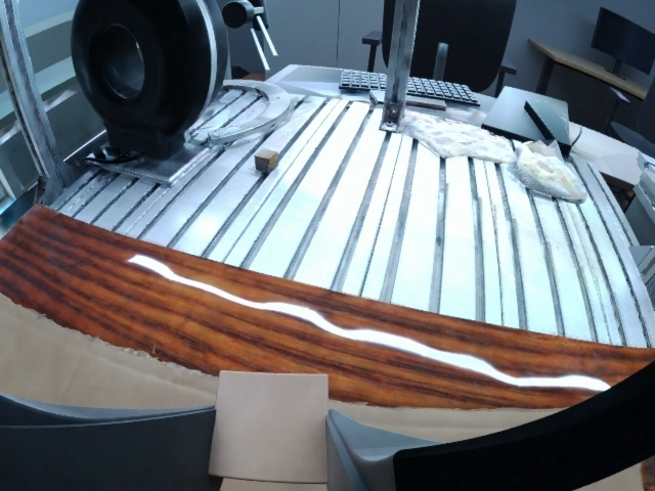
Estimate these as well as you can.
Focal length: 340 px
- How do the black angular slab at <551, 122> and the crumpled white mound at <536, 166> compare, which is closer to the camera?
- The crumpled white mound.
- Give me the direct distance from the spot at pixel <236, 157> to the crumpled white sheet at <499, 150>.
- 373 mm.
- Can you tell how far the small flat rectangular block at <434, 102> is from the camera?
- 584 mm.
